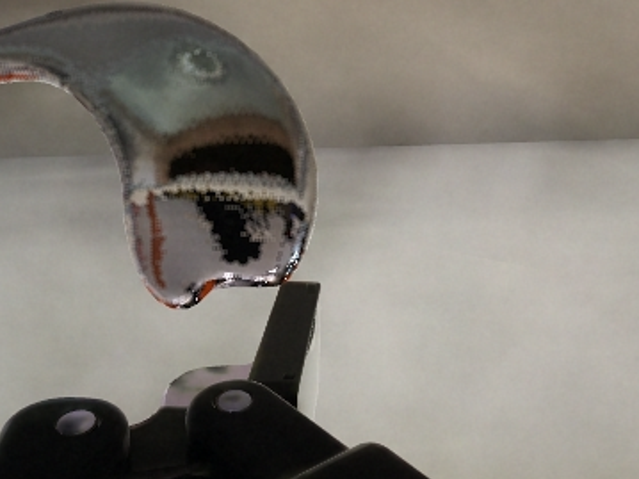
Which is further off, the faucet handle located at (180, 105) or the surface at (525, 111)?
The surface at (525, 111).
Compute the depth of the surface at (508, 214) in camera coordinates. [centimeters]
23.5 cm.
How far from the camera would you say the surface at (558, 465) is? [centimeters]
19.7 cm.
